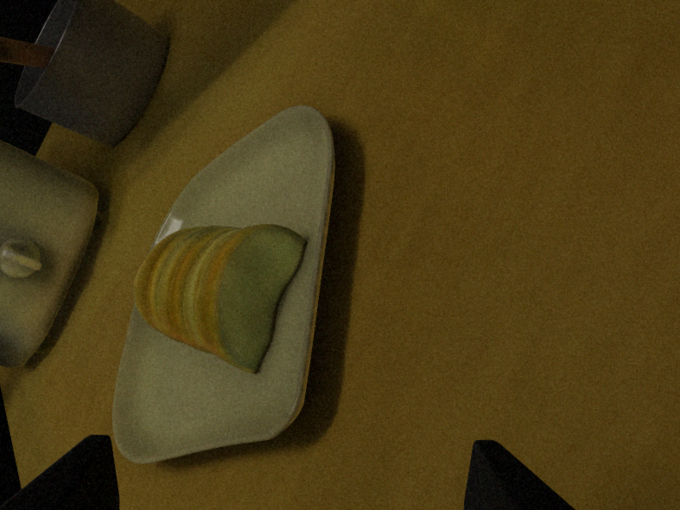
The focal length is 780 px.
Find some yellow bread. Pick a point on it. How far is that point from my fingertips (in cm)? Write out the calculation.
Where the fingertips would meet: pixel (291, 471), depth: about 11.0 cm
Yellow bread: pixel (193, 284), depth: about 29.4 cm
Ahead = object depth - fingertip depth = 29.4 - 11.0 = 18.4 cm
Right of the fingertips: about -3.8 cm
Down from the fingertips: about -2.4 cm
Total distance = sqrt(ahead^2 + right^2 + down^2) = sqrt(18.4^2 + (-3.8)^2 + (-2.4)^2) = 18.9 cm
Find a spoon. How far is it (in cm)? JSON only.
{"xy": [6, 47], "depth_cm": 46.4}
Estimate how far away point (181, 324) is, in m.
0.306
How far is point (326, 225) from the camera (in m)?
0.272
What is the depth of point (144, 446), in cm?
32.4
